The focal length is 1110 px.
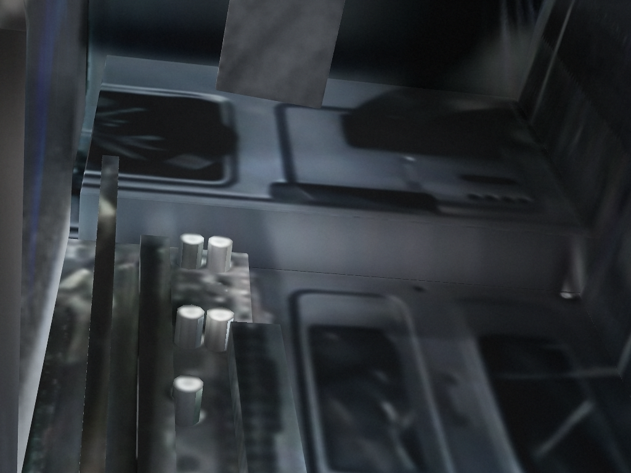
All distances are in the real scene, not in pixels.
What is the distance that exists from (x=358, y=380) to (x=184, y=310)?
0.161ft

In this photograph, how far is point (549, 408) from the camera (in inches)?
11.24

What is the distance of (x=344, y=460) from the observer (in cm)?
25.7

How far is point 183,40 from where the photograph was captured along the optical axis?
1.276 feet

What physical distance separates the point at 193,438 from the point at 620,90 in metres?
0.162

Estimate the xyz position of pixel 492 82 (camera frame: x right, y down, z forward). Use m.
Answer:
(0.065, -0.056, 0.407)

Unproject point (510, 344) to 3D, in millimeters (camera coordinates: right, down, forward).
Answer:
(54, 30, 308)

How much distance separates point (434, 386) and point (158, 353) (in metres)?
0.074

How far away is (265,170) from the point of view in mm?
332

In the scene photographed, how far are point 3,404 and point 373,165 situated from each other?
0.624 feet

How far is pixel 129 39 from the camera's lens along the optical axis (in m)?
0.387

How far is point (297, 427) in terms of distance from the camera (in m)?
0.236

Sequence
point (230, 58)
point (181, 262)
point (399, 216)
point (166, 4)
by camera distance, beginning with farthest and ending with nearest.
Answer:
1. point (166, 4)
2. point (399, 216)
3. point (181, 262)
4. point (230, 58)

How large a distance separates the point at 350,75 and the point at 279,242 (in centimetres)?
10.5

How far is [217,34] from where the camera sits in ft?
1.276

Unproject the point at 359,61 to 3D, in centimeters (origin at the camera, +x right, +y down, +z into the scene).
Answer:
(1.6, -6.3, 39.9)

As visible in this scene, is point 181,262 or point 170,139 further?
point 170,139

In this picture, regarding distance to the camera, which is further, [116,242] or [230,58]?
[116,242]

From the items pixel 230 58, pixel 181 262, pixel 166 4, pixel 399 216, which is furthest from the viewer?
pixel 166 4

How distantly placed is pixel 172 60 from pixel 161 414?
0.185 meters

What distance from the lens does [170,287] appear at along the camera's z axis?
0.917 feet

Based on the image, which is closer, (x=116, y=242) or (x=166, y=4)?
(x=116, y=242)

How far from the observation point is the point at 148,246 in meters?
0.295
